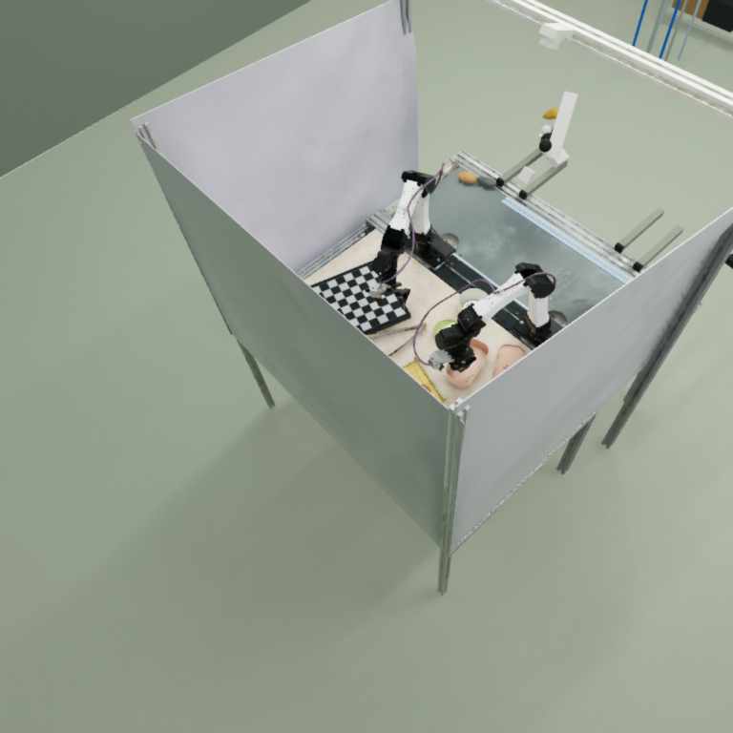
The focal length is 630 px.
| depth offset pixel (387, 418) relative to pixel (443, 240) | -1.03m |
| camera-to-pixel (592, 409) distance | 2.18m |
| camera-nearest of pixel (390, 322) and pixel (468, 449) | Pixel (468, 449) |
